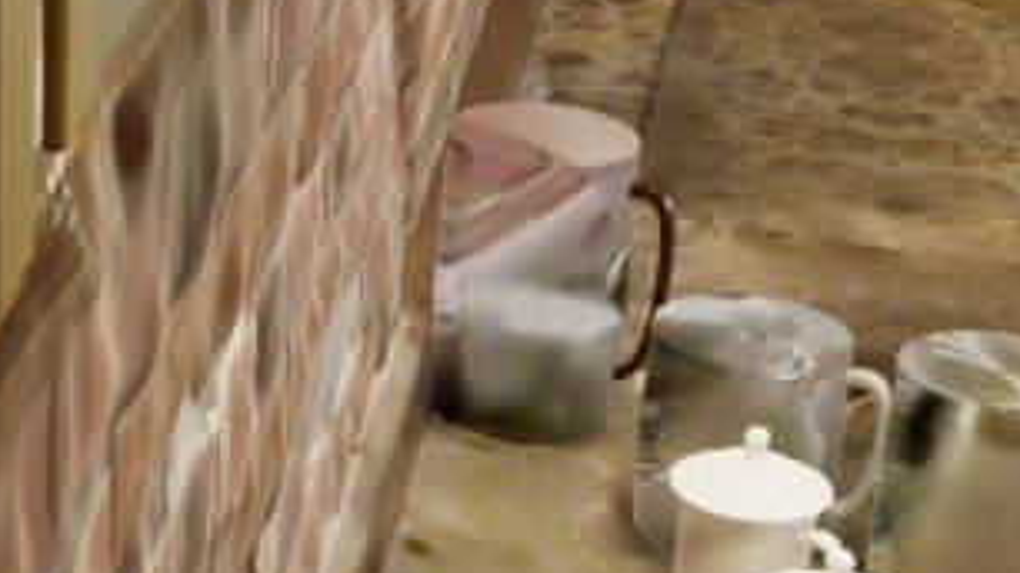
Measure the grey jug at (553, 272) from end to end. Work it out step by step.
Real size ~ 22.8 cm
Endpoints: (538, 448), (568, 107)
Size in the image = sqrt((568 - 538)**2 + (448 - 107)**2) = 342 px
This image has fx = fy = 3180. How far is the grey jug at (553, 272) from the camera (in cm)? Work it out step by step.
Depth = focal length * real size / size in the image = 3180 * 22.8 / 342 = 212.0 cm
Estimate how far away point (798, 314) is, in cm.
202.2
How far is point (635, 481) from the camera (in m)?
2.11
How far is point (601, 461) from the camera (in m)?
2.13
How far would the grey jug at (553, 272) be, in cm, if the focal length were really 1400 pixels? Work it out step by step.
Depth = focal length * real size / size in the image = 1400 * 22.8 / 342 = 93.3 cm
